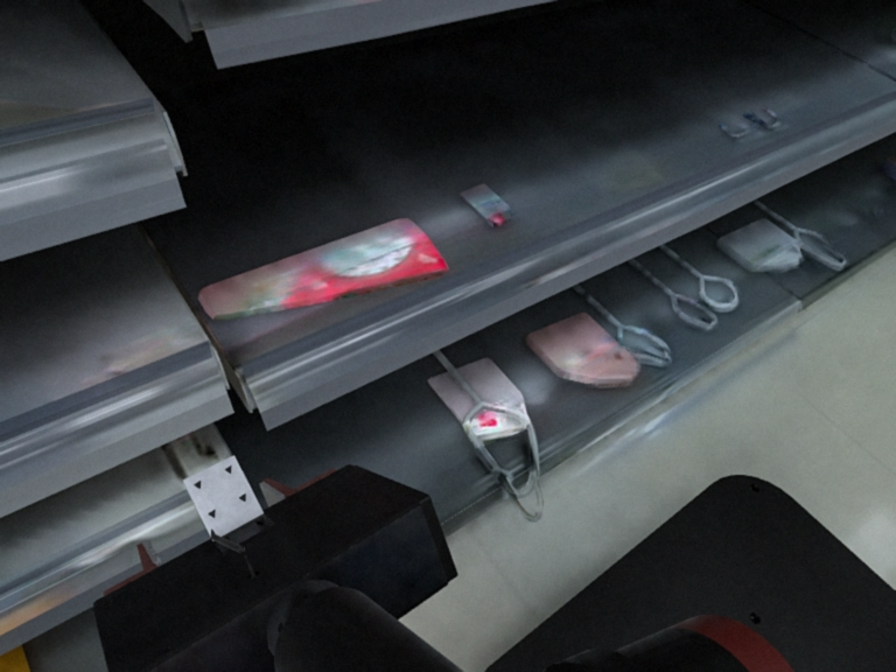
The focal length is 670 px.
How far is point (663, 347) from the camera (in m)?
1.28
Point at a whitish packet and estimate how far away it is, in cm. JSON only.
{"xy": [741, 244], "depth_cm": 149.5}
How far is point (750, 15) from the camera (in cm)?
125.3
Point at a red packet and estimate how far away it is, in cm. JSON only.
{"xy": [278, 286], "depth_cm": 63.2}
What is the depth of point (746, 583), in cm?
81.9
